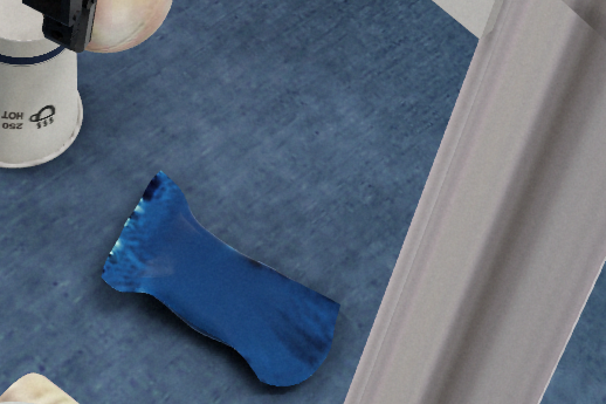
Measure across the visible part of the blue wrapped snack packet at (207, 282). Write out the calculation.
Real size ≈ 11.5 cm
Edge pixels: (126, 221), (320, 366)
Size in the image = √((320 − 126)² + (366 − 221)²) = 242 px
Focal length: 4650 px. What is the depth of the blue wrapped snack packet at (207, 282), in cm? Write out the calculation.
Depth = focal length × real size ÷ size in the image = 4650 × 11.5 ÷ 242 = 221.0 cm
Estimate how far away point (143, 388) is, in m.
2.180
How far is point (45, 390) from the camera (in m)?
2.113
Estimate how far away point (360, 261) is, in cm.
223.6
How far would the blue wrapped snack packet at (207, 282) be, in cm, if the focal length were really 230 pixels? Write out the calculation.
Depth = focal length × real size ÷ size in the image = 230 × 11.5 ÷ 242 = 10.9 cm
